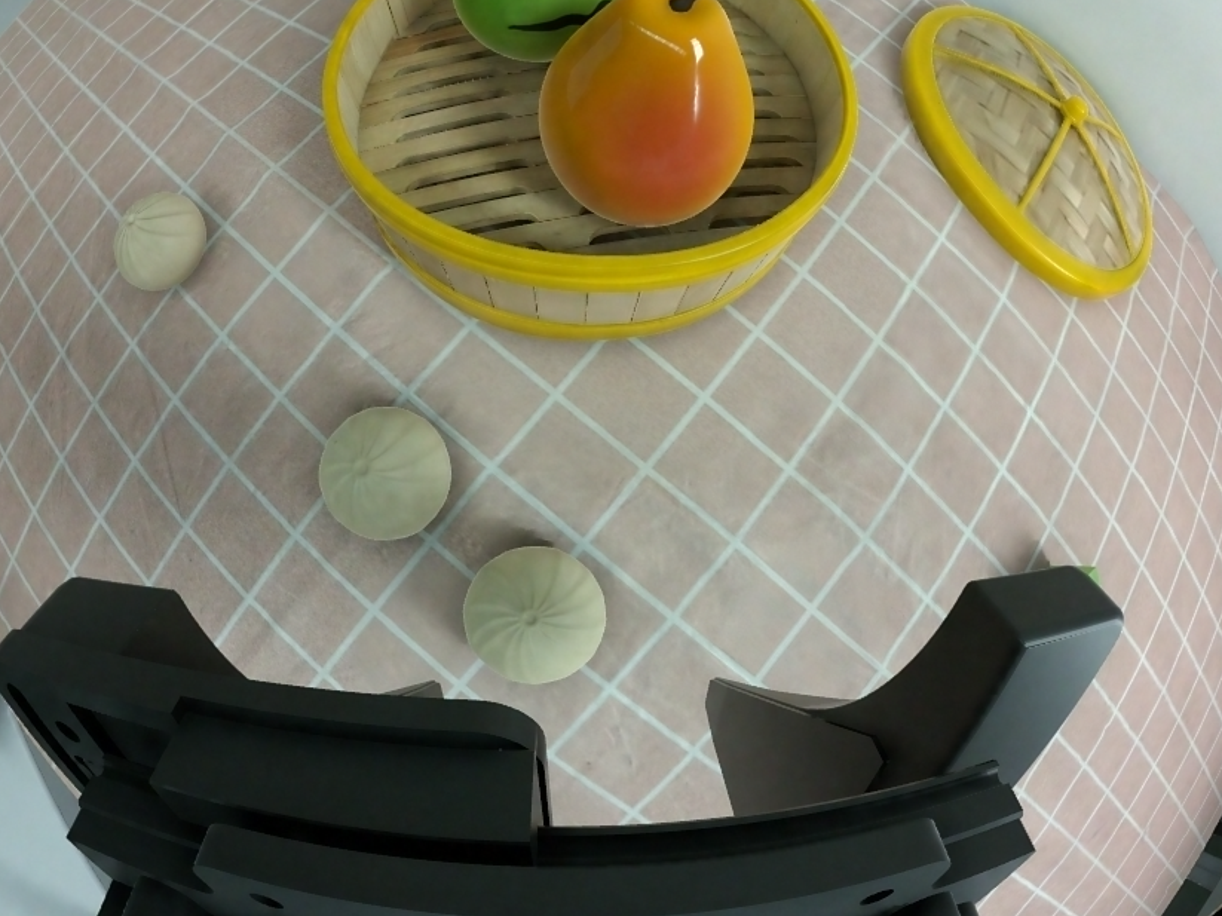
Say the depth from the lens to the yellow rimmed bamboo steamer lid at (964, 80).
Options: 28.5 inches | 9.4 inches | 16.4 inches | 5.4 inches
9.4 inches
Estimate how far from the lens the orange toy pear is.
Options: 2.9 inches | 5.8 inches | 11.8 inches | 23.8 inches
5.8 inches
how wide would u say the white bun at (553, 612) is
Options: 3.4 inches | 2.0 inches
2.0 inches
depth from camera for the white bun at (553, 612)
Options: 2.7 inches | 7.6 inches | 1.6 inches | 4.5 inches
7.6 inches
